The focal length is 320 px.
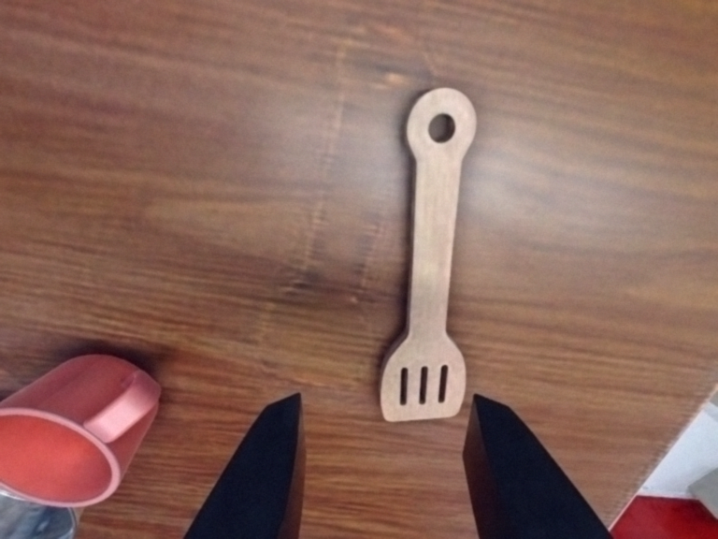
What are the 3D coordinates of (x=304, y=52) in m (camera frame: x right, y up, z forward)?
(-0.019, 0.075, 0.110)

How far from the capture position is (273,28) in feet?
0.351

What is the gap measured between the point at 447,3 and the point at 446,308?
112mm

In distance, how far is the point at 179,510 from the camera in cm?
21.3

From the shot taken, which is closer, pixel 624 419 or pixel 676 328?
pixel 676 328

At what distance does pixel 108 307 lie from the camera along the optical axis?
0.492 feet

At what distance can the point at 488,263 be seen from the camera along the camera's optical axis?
0.141 metres

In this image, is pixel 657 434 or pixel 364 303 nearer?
pixel 364 303

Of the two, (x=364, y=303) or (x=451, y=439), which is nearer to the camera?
(x=364, y=303)

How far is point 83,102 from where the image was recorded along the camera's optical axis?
11.6 cm

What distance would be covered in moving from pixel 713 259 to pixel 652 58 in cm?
9.4

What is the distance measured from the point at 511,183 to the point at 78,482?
0.772ft

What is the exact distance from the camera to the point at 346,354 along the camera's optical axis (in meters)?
0.161

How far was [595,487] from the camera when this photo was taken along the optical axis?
0.204 meters

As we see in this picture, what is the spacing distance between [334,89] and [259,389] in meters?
0.148

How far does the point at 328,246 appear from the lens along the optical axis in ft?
0.453

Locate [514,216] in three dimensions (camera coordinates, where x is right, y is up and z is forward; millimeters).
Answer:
(65, 22, 133)

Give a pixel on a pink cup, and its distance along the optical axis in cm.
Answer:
[45, 426], 15.4 cm

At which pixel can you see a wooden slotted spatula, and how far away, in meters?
(423, 281), 0.135 meters
